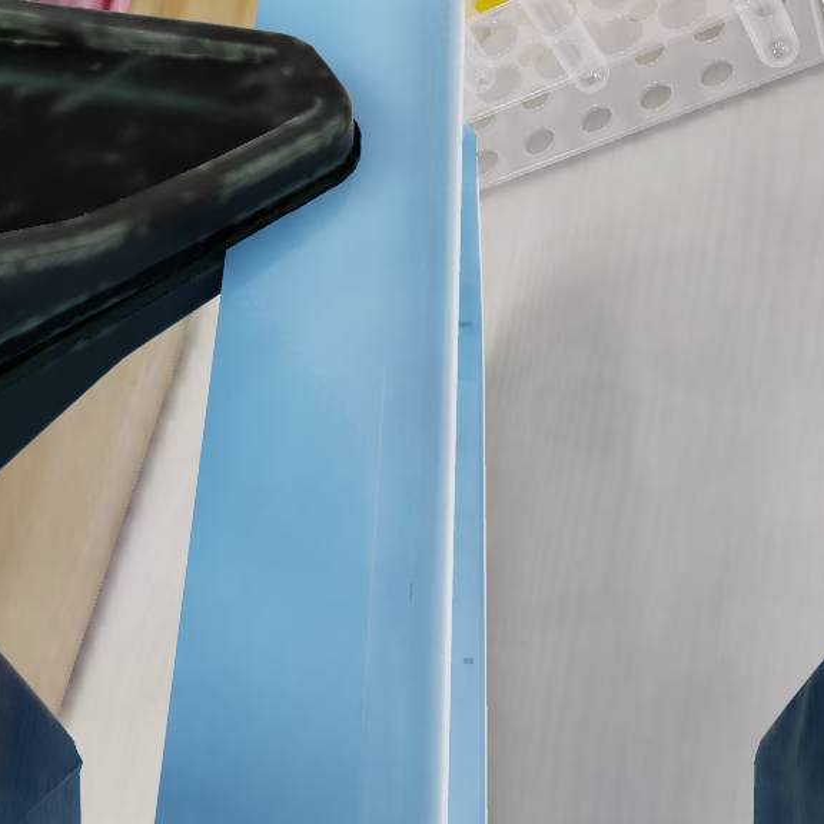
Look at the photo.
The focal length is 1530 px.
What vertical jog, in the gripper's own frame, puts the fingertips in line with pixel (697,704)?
112 mm down.
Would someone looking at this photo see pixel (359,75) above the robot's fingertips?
Yes.
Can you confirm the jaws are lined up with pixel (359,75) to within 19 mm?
No.
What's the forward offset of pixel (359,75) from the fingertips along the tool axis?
About 55 mm.
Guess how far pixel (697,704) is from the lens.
About 355 mm.
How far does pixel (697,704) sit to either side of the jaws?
58 mm to the right.
